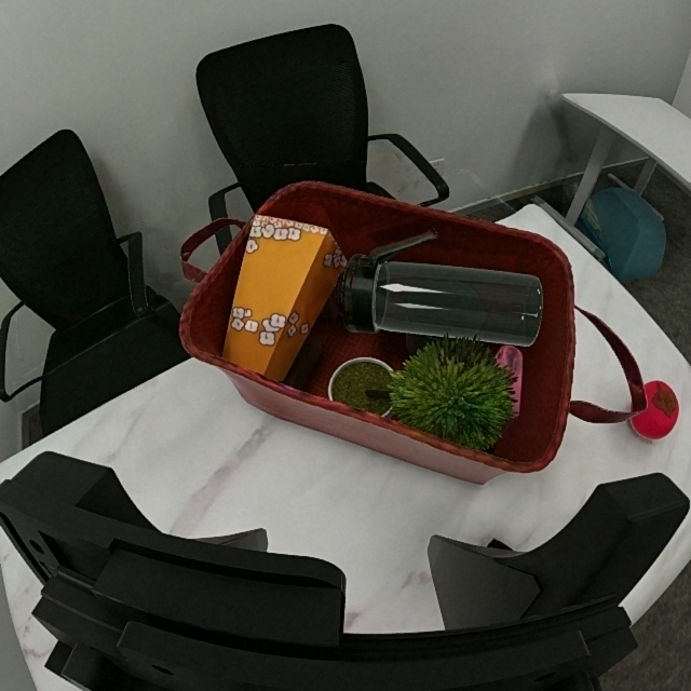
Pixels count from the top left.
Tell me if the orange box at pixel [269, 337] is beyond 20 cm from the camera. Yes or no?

Yes

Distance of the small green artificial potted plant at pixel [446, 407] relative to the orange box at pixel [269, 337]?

20.3 cm

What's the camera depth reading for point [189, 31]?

58.6 cm

